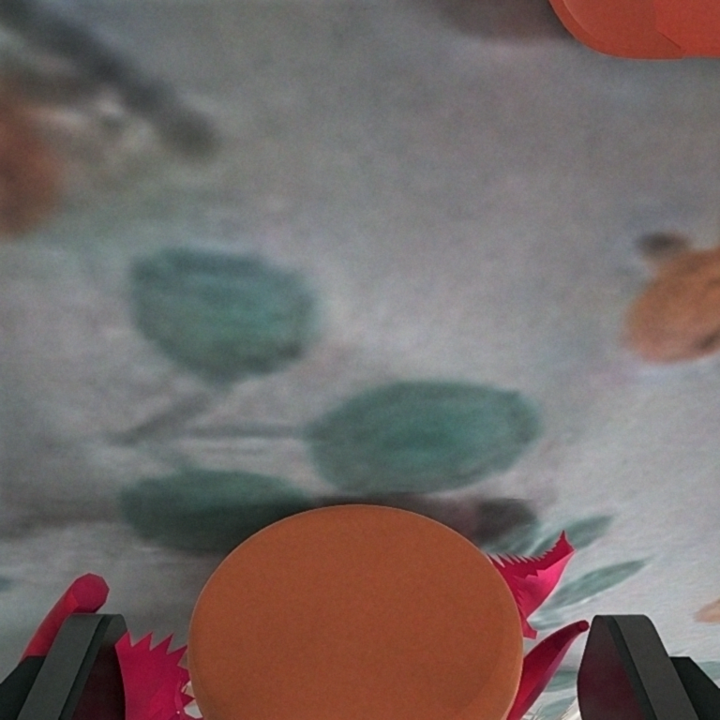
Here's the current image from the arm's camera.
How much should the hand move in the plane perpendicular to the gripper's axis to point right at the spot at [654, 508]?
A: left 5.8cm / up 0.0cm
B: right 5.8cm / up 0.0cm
B
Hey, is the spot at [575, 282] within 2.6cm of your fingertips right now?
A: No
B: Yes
A
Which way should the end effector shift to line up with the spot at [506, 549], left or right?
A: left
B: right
B
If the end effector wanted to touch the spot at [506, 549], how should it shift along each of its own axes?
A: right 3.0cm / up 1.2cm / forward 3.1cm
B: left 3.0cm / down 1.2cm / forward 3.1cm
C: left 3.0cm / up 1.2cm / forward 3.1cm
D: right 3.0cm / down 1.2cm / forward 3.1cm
D
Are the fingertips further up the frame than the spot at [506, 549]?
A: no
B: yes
A
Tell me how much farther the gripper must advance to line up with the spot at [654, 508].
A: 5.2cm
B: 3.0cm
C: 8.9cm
B
